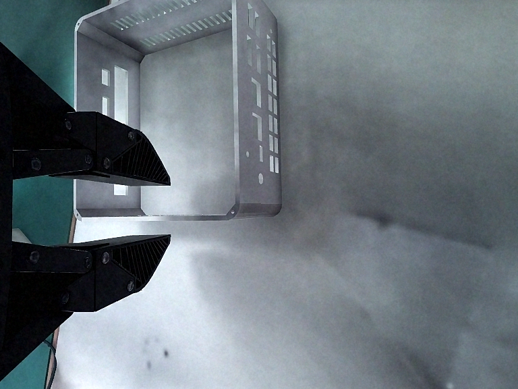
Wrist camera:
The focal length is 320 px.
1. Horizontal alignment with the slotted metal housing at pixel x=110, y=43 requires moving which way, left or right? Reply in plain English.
Going by the photo, left.
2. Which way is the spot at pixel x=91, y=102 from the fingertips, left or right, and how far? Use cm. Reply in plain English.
That's 5.7 cm left.
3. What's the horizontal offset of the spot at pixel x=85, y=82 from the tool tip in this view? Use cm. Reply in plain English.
Best guess: 5.9 cm left.
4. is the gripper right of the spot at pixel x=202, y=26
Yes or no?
No
